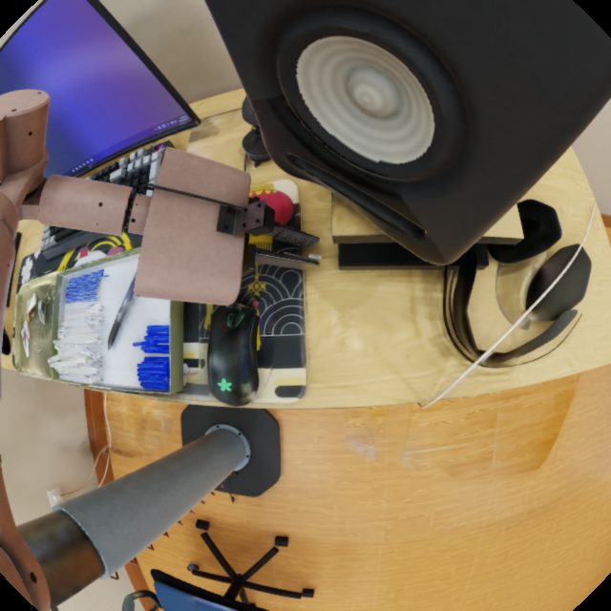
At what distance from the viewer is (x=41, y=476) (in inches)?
26.34

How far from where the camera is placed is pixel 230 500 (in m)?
1.008

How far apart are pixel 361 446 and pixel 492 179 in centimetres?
107.7

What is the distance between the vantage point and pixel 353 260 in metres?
0.323

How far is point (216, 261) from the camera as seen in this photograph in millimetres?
236

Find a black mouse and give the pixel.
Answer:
(235, 326)

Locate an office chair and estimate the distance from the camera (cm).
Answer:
[165,583], 59.5 cm

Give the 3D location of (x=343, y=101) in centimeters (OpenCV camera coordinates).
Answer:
(2.1, -11.4, 12.7)

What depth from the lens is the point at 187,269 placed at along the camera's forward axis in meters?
0.219

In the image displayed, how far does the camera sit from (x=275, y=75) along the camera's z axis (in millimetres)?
119

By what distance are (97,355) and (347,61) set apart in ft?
1.607

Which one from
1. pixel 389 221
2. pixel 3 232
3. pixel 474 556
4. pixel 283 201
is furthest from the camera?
pixel 474 556

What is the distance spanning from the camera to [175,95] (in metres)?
0.289

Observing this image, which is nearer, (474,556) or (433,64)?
(433,64)

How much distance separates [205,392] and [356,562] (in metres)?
1.234

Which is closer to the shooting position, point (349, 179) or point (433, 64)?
point (433, 64)

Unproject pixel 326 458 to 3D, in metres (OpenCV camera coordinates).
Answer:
(0.081, 0.603, 0.986)

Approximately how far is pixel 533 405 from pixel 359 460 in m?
0.799

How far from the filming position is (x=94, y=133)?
12.19 inches
